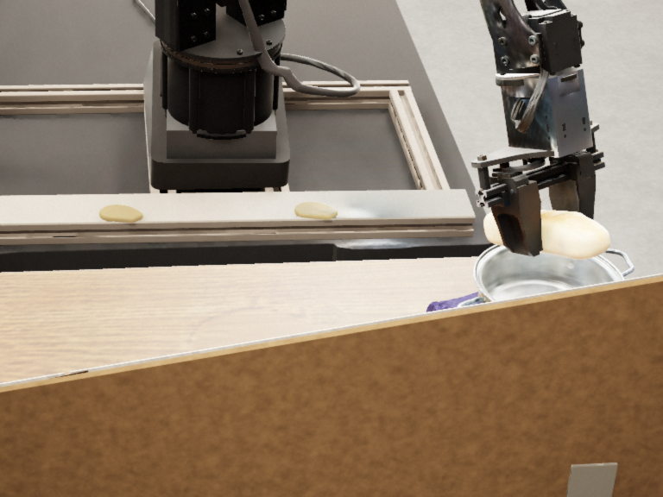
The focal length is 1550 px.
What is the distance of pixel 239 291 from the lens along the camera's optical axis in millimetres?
1075

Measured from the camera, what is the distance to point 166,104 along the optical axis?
4.048ft

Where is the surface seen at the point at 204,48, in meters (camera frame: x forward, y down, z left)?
(1.172, -0.151, 0.096)

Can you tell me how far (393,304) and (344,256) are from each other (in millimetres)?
146

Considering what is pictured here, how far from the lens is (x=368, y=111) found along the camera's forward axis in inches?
55.23

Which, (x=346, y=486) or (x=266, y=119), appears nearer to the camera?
(x=346, y=486)

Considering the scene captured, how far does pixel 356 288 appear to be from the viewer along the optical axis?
3.560 feet

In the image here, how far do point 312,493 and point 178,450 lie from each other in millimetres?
73

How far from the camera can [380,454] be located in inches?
29.87

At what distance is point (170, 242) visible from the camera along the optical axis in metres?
1.198

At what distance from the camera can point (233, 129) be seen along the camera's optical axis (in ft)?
3.969

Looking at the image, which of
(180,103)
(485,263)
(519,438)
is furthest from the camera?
(180,103)

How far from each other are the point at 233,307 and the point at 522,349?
35.9 centimetres

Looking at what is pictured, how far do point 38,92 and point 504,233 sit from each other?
21.62 inches

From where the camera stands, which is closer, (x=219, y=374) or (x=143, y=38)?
(x=219, y=374)

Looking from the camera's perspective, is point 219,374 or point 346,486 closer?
point 219,374

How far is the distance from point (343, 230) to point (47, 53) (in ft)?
1.363

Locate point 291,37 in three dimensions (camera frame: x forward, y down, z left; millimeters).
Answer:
(1530, -208, 40)

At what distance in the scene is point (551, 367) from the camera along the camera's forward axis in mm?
744

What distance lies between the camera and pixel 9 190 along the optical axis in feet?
4.110

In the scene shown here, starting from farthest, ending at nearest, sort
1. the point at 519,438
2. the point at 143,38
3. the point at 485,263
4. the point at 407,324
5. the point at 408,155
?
the point at 143,38 > the point at 408,155 > the point at 485,263 > the point at 519,438 > the point at 407,324

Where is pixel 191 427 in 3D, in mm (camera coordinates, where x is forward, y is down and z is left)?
(734, 85, 66)

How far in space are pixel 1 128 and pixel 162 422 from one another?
2.196ft
